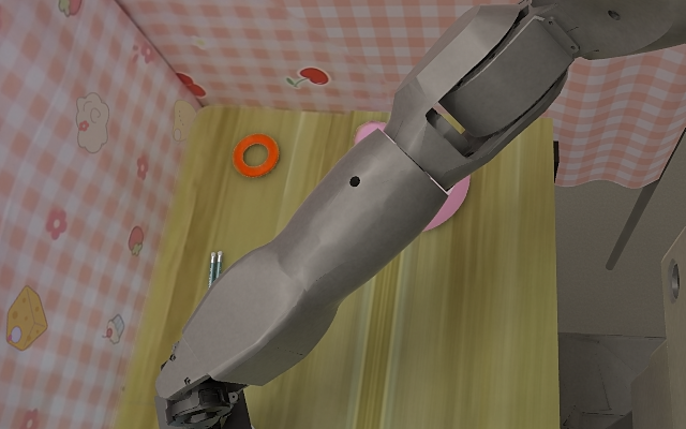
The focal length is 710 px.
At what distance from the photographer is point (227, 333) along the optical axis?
0.665 m

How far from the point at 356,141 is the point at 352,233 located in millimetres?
467

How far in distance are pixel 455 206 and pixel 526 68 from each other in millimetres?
433

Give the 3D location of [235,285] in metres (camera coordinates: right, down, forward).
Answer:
(-0.103, 0.068, 0.676)

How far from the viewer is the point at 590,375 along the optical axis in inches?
54.50

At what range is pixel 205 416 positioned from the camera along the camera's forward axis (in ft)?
2.264

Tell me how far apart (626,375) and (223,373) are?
98.8 cm

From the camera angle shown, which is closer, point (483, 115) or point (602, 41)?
point (602, 41)

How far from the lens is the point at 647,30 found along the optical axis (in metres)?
0.517

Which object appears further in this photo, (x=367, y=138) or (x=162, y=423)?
(x=162, y=423)

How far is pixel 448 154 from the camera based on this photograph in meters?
0.640

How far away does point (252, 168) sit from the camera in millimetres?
1112

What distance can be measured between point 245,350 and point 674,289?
0.365 m

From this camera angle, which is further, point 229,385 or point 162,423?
point 162,423

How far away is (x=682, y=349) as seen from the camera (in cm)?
47.4

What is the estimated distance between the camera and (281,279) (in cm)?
65.9

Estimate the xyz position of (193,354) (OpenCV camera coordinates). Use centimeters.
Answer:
(-14.3, 13.4, 67.5)

